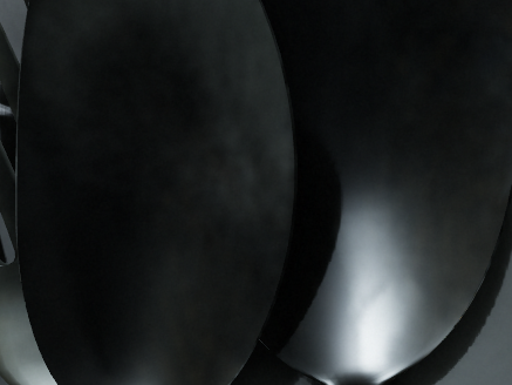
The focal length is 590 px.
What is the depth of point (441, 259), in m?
0.075
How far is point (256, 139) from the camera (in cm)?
6.6
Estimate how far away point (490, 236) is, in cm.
7.2
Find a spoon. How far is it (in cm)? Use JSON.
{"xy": [177, 128], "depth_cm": 7.0}
